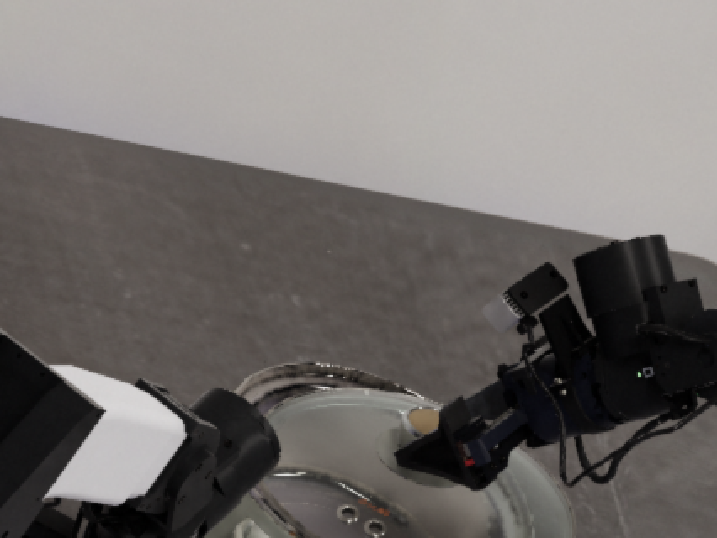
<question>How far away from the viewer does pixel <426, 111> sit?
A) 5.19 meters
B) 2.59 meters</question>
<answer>B)</answer>
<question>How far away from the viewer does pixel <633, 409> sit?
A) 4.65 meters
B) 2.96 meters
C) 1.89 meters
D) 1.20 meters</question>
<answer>C)</answer>
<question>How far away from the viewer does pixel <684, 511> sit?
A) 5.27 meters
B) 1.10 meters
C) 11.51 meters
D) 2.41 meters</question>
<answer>D)</answer>
